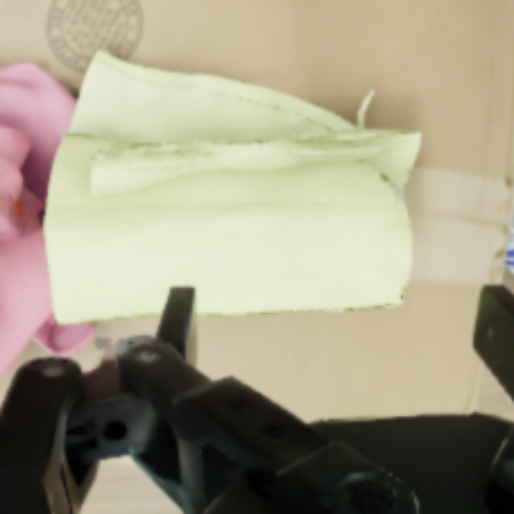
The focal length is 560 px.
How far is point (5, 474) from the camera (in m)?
0.077
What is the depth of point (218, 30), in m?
0.268
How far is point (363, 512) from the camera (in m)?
0.063
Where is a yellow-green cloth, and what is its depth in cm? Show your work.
Location: (236, 198)
Endpoints: (50, 185), (407, 212)
Apparent span = sqrt((407 - 50)**2 + (212 - 185)**2) = 358 px
Real span ~ 15.5 cm
Depth = focal length * real span / apparent span = 560 * 15.5 / 358 = 24.2 cm
